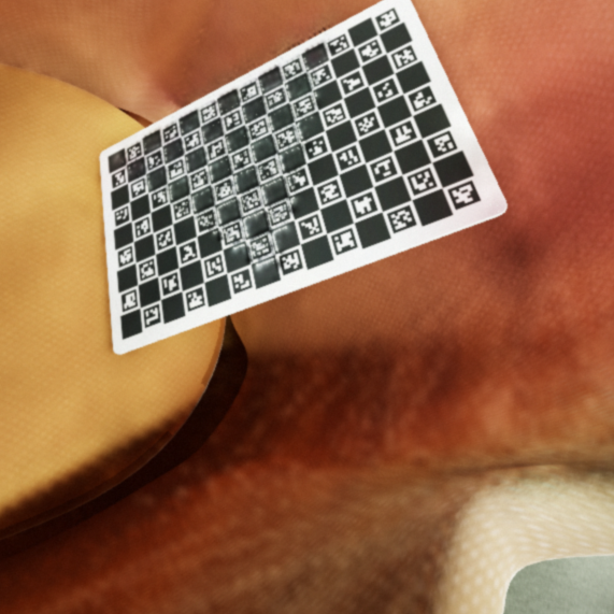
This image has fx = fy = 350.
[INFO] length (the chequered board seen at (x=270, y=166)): 30 centimeters
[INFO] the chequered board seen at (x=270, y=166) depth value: 27 centimeters
